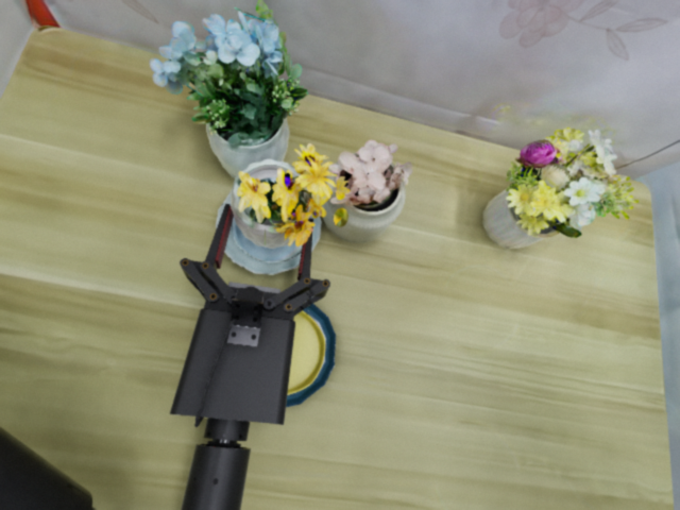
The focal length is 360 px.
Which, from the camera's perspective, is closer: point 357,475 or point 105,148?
point 357,475

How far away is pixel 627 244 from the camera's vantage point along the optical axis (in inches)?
23.45

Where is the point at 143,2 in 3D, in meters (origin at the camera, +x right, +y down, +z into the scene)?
(-0.252, -0.324, 0.461)

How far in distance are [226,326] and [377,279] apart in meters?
0.238

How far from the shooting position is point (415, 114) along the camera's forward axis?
581 millimetres

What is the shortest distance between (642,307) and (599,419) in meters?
0.195

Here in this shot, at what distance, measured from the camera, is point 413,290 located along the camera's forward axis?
515mm

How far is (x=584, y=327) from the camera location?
0.546m

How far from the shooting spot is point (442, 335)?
0.506m

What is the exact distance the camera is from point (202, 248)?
0.480 metres

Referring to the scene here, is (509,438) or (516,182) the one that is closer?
(516,182)

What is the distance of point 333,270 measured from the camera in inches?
19.77

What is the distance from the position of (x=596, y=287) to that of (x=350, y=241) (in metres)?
0.401

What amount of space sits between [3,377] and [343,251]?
1.400 feet

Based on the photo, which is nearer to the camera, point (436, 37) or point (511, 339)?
point (436, 37)

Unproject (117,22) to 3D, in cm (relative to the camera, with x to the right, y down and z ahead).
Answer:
(-30.9, -32.2, 49.9)

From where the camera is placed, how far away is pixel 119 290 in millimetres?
450
